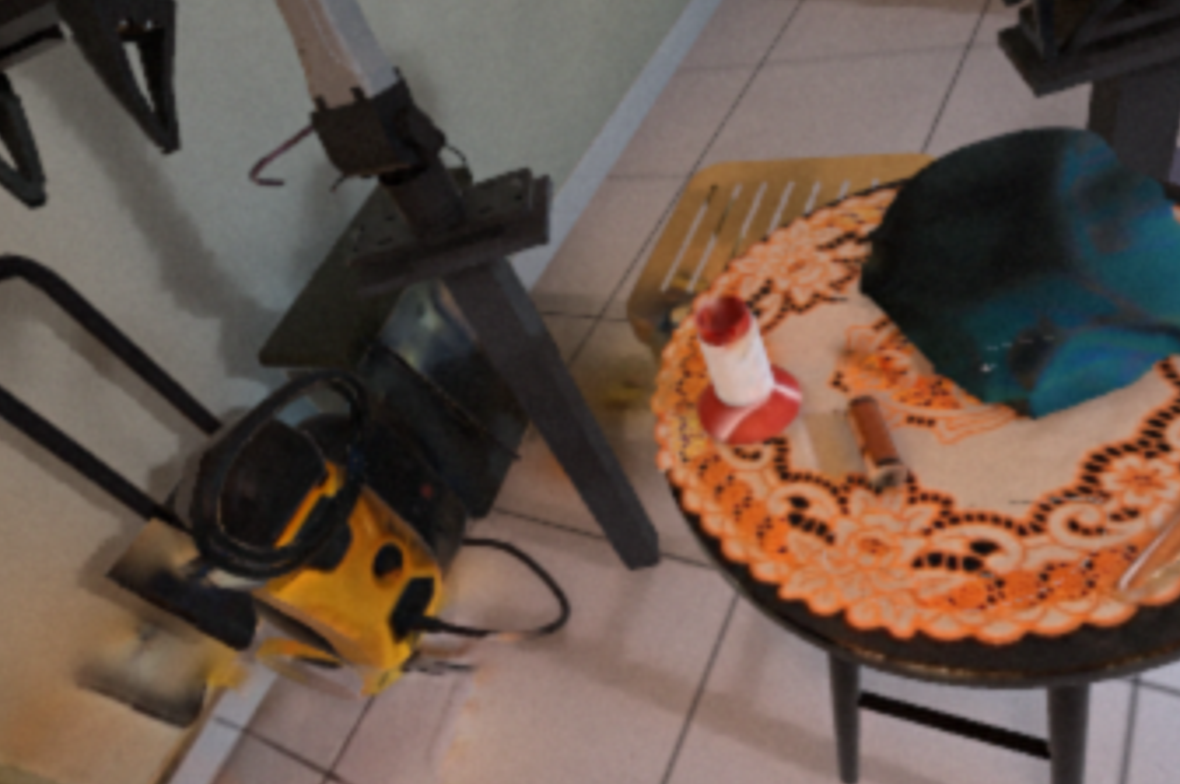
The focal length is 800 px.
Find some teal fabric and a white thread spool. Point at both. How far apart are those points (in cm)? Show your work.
Teal fabric: at (1069, 306), depth ≈ 52.4 cm
White thread spool: at (737, 348), depth ≈ 50.7 cm
Difference across the image ≈ 22.2 cm
Depth difference = 52.4 - 50.7 = 1.7 cm
Straight-line distance = sqrt(difference across the image^2 + depth difference^2) = sqrt(22.2^2 + 1.7^2) = 22.3 cm
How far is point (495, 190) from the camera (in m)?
0.794
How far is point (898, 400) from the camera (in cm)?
53.3
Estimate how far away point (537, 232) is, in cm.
78.0
